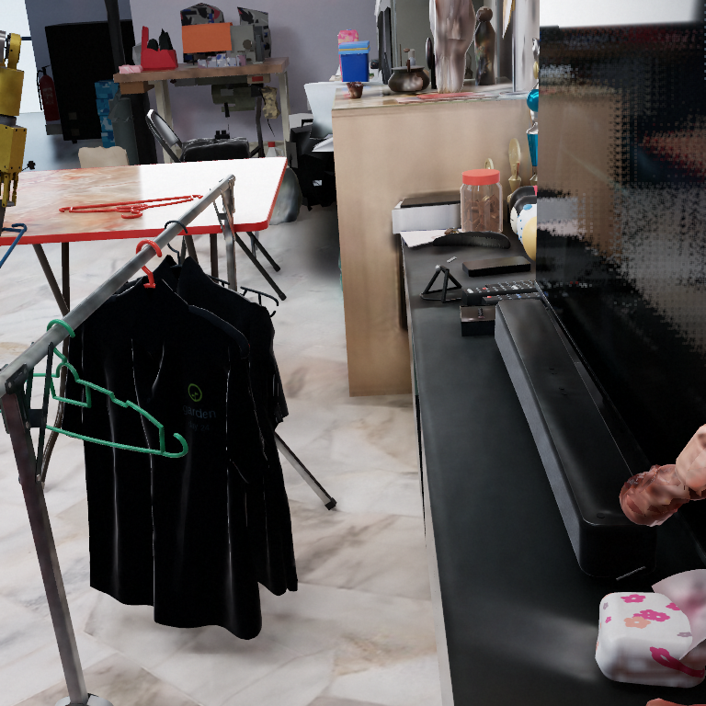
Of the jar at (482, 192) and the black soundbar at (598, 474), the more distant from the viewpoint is the jar.
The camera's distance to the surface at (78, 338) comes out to 1.8 meters.
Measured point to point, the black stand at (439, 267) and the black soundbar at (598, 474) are 1.0 meters apart.
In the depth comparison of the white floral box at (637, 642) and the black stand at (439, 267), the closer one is the white floral box.
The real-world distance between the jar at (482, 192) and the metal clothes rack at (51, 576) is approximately 1.7 meters.
